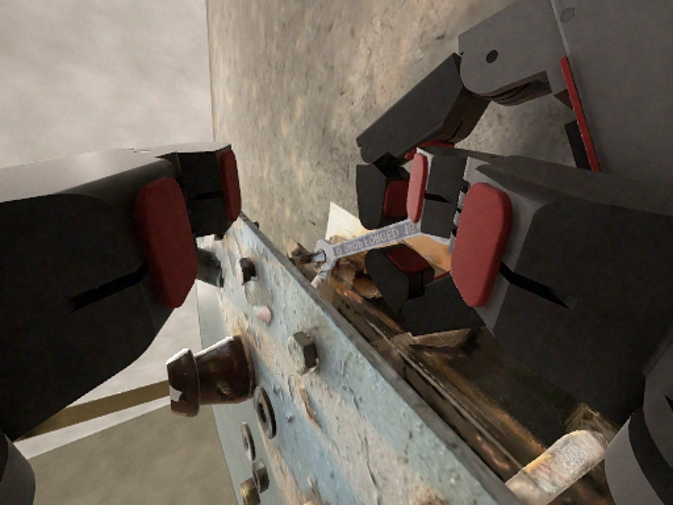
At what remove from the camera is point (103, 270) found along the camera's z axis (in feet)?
0.18

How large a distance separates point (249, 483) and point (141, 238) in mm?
267

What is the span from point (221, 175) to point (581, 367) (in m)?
0.14

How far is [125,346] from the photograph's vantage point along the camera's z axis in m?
0.06

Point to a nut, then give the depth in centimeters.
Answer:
(260, 466), 20.3 centimeters

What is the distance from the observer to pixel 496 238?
2.67 inches

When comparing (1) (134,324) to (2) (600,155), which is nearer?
(1) (134,324)

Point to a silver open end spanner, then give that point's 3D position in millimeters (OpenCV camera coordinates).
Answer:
(331, 257), at (-5, 5, 284)

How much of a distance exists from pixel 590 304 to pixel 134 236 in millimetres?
97

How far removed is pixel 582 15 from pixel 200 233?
7.58 inches

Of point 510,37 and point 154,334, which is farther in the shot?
point 510,37

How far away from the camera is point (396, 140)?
199 millimetres

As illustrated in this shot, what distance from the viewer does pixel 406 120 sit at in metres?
0.19

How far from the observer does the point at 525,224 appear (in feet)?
0.20

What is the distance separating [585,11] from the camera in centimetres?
11.6

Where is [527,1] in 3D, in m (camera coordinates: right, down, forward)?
(0.091, -0.120, 0.131)

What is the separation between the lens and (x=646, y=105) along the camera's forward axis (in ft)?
0.35

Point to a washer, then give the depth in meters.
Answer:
(270,432), 0.173 meters

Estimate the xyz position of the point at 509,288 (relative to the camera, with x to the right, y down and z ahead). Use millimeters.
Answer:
(42, 9, 66)

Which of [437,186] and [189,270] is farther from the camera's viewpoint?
[437,186]

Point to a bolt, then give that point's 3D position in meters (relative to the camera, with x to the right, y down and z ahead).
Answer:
(297,350), at (-0.016, 0.041, 0.115)
